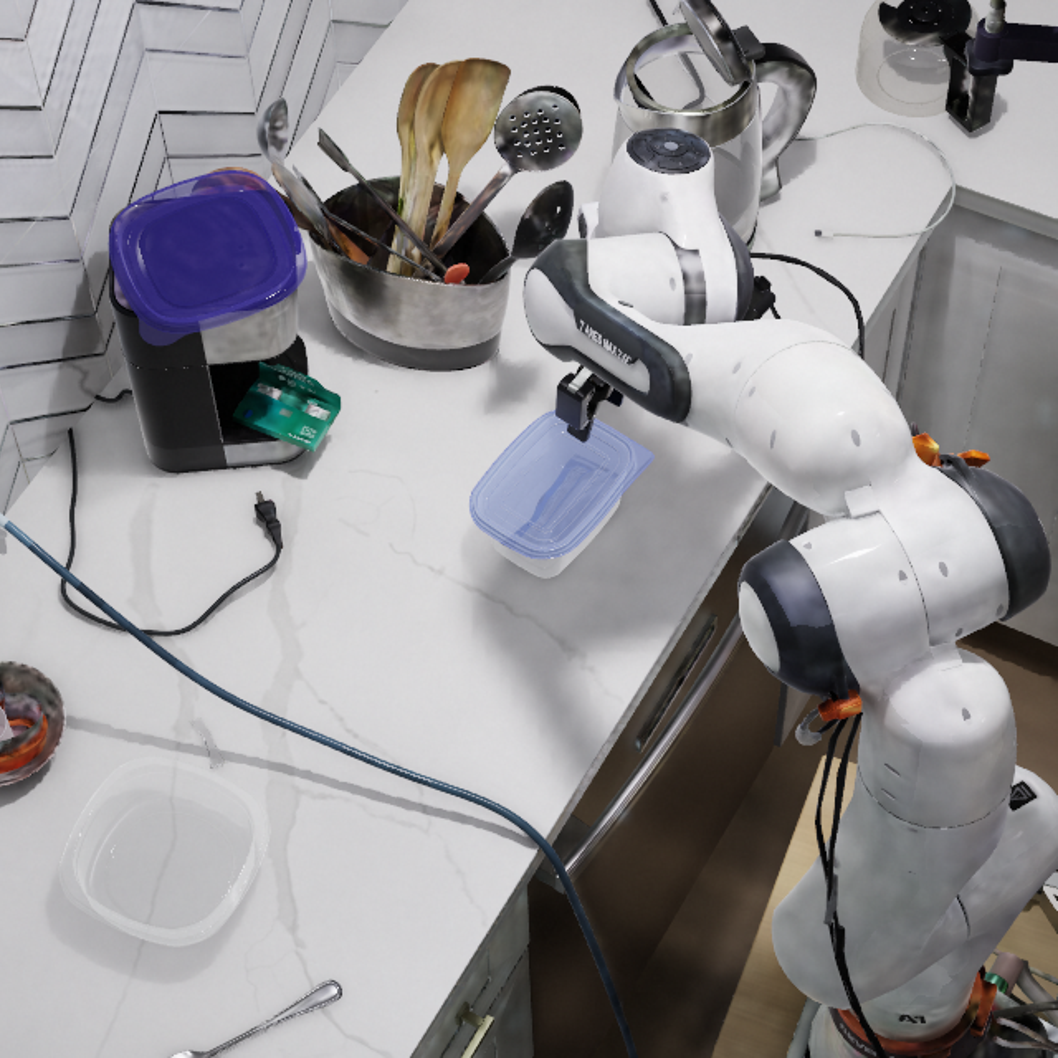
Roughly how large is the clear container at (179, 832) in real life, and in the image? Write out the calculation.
Actual span ≈ 17.0 cm
Edge pixels: (124, 932), (205, 768)
Span in the image = √((205 - 124)² + (932 - 768)²) = 183 px
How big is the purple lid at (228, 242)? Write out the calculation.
Actual span ≈ 17.1 cm
Edge pixels: (120, 286), (292, 217)
Span in the image = √((292 - 120)² + (286 - 217)²) = 185 px
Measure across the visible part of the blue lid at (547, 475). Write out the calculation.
Actual span ≈ 11.7 cm
Edge pixels: (510, 444), (601, 520)
Span in the image = √((601 - 510)² + (520 - 444)²) = 119 px
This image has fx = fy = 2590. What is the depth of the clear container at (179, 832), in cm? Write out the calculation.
Distance from the camera = focal length · actual span / span in the image = 2590 · 17.0 / 183 = 240.6 cm
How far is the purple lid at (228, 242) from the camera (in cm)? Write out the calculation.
Distance from the camera = focal length · actual span / span in the image = 2590 · 17.1 / 185 = 239.4 cm
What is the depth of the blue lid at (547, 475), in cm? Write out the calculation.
Distance from the camera = focal length · actual span / span in the image = 2590 · 11.7 / 119 = 254.6 cm
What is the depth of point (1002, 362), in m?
2.875
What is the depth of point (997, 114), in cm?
269.8
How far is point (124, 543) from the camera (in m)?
2.532
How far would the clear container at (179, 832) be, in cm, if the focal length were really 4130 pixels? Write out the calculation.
Distance from the camera = focal length · actual span / span in the image = 4130 · 17.0 / 183 = 383.7 cm
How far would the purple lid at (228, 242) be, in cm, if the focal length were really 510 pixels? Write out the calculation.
Distance from the camera = focal length · actual span / span in the image = 510 · 17.1 / 185 = 47.1 cm
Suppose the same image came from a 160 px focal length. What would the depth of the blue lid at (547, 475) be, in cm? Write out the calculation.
Distance from the camera = focal length · actual span / span in the image = 160 · 11.7 / 119 = 15.7 cm
